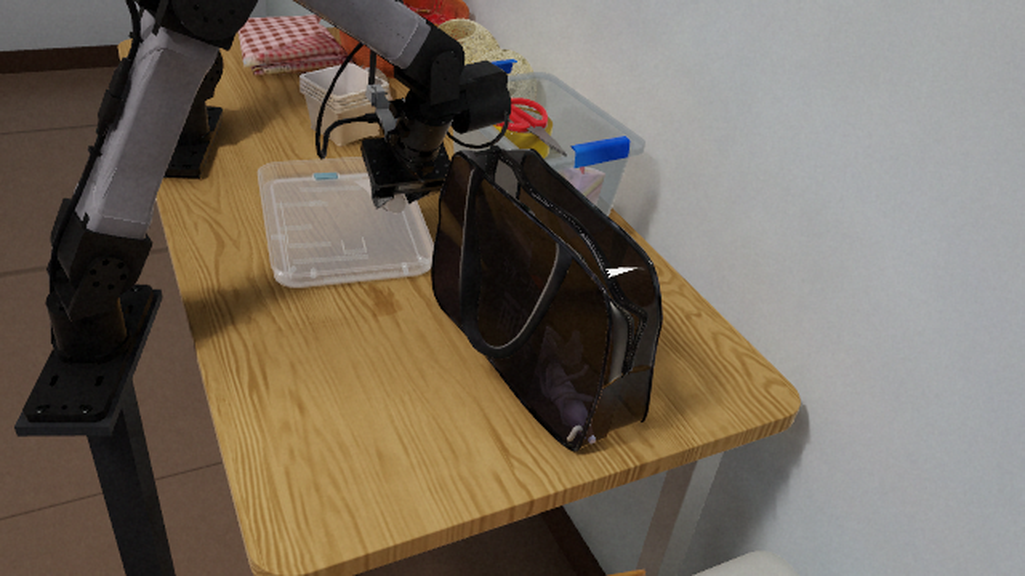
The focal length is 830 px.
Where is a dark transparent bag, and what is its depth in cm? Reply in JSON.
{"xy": [550, 277], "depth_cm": 75.9}
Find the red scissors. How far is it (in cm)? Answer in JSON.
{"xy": [526, 120], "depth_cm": 113.3}
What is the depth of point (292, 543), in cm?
68.9
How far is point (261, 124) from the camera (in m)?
1.286
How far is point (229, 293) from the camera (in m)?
0.943
